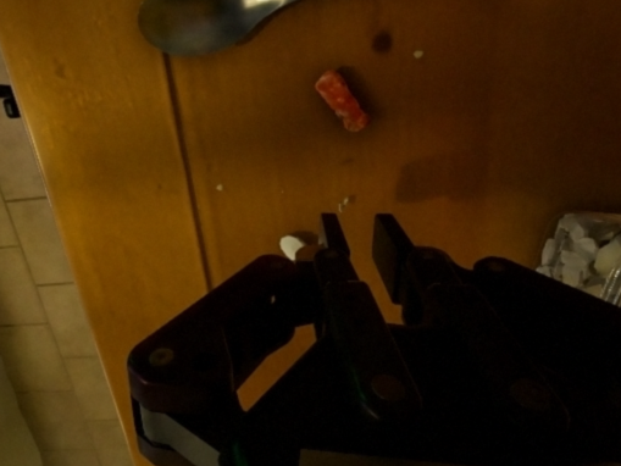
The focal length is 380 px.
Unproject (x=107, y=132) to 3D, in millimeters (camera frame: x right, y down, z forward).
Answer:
(-106, -53, 182)

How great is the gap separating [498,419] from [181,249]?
17.8 centimetres

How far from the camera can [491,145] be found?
0.657 ft

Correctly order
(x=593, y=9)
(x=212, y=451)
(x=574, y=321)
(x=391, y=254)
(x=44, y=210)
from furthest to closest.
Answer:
(x=44, y=210), (x=593, y=9), (x=391, y=254), (x=574, y=321), (x=212, y=451)

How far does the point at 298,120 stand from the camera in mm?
187

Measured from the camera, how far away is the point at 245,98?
0.591 feet

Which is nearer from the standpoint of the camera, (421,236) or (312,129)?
(312,129)

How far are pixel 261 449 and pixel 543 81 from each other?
0.654 feet

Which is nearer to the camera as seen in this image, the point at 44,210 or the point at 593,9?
the point at 593,9

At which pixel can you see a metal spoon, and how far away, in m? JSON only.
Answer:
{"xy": [215, 16], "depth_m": 0.160}

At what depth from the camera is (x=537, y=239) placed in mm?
226

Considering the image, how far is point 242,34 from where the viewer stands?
0.162 m

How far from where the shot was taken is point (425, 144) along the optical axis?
198 millimetres

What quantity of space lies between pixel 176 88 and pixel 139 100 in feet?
0.066

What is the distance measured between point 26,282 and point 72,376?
0.417m

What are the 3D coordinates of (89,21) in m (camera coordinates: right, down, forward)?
(-0.105, -0.101, 0.158)

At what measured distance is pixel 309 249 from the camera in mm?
142

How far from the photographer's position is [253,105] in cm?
18.2
